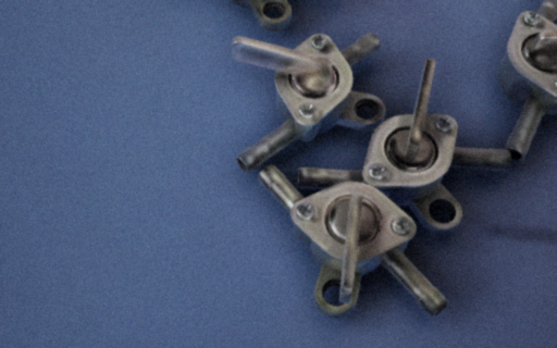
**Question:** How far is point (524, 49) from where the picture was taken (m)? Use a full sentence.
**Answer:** In this image, the depth of point (524, 49) is roughly 0.198 metres.

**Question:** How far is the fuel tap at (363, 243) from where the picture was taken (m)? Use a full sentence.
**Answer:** In this image, the depth of the fuel tap at (363, 243) is roughly 0.170 metres.

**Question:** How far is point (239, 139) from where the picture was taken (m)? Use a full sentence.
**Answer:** In this image, the depth of point (239, 139) is roughly 0.200 metres.

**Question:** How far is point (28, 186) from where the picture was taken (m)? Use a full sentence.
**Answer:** In this image, the depth of point (28, 186) is roughly 0.191 metres.

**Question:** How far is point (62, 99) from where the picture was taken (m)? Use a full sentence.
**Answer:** In this image, the depth of point (62, 99) is roughly 0.205 metres.

